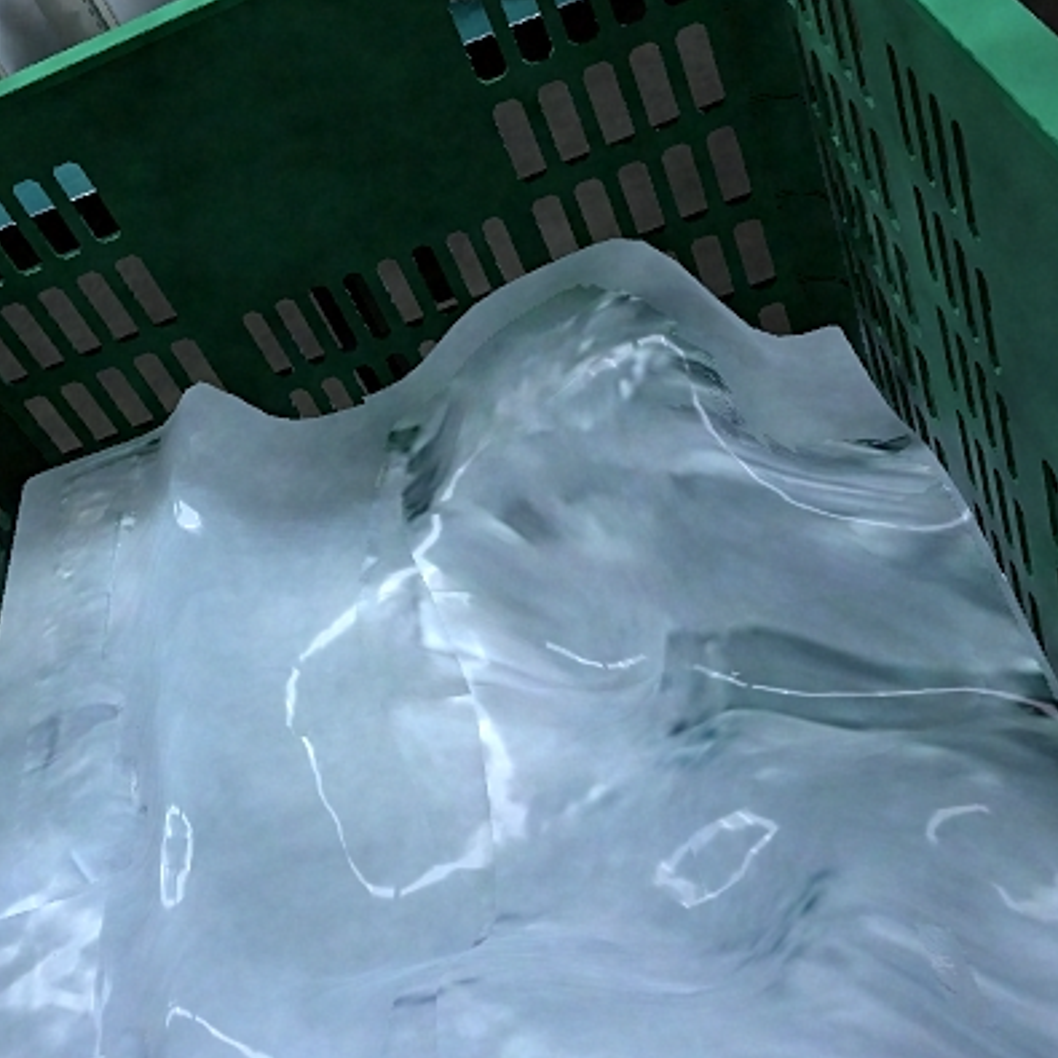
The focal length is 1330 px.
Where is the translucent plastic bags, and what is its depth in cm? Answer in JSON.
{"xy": [697, 483], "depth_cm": 57.9}
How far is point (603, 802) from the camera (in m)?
0.540
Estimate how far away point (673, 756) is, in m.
0.540
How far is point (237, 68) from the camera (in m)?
0.603
